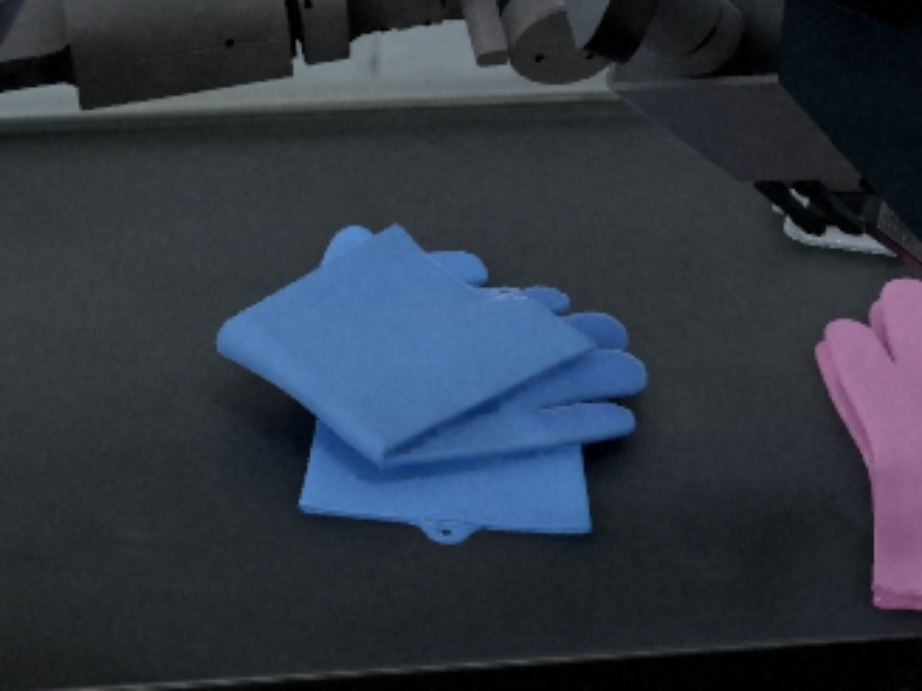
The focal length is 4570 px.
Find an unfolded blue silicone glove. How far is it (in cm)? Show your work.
Position in the image: (492, 483)
Edge pixels: (304, 474), (589, 502)
Size in pixels = sqrt((589 - 304)^2 + (502 - 474)^2) = 286 px
Actual size ≈ 12.8 cm
Distance = focal length * actual size / size in pixels = 4570 * 12.8 / 286 = 204.5 cm
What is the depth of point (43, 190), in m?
2.360
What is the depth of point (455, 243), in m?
2.318
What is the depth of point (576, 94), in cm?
248.9
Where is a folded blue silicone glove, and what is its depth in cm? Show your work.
Position in the image: (463, 390)
Edge pixels: (268, 296), (611, 437)
Size in pixels = sqrt((611 - 268)^2 + (437 - 296)^2) = 371 px
Actual size ≈ 17.5 cm
Distance = focal length * actual size / size in pixels = 4570 * 17.5 / 371 = 215.6 cm
